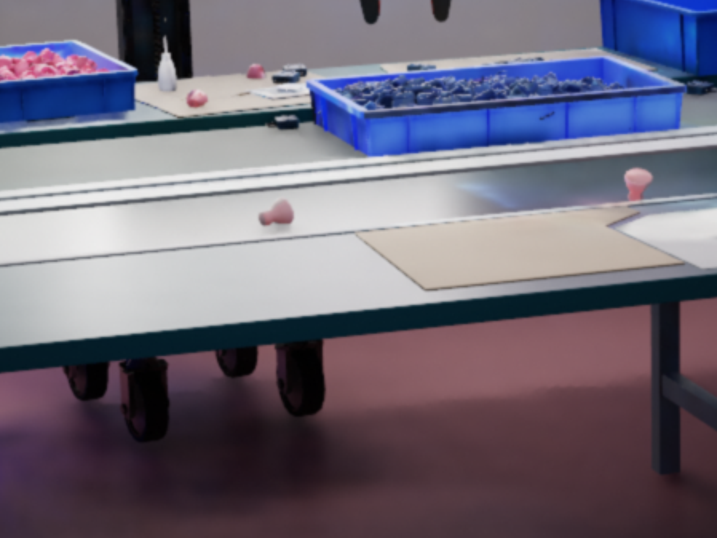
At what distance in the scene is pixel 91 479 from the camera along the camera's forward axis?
4831 mm

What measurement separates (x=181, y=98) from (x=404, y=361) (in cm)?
118.4

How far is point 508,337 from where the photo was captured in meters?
5.717

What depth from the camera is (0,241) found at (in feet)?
11.867

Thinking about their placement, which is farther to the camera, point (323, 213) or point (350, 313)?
point (323, 213)

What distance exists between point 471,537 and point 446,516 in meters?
0.119

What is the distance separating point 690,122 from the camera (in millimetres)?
4328

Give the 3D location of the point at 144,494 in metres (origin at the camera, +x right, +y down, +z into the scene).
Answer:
(-0.386, 0.406, 4.740)

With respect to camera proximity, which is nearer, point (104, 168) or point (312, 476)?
point (104, 168)

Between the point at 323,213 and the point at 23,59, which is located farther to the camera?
the point at 23,59

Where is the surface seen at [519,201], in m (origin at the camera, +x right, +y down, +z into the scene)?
(0.231, -0.096, 3.763)

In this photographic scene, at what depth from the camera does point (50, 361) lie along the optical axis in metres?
3.054

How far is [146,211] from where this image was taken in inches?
148.85

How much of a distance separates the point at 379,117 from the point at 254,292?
0.892 meters

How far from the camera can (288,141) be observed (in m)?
4.278

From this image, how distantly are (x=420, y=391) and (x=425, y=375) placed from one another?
118 mm

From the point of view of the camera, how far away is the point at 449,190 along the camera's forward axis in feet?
12.645
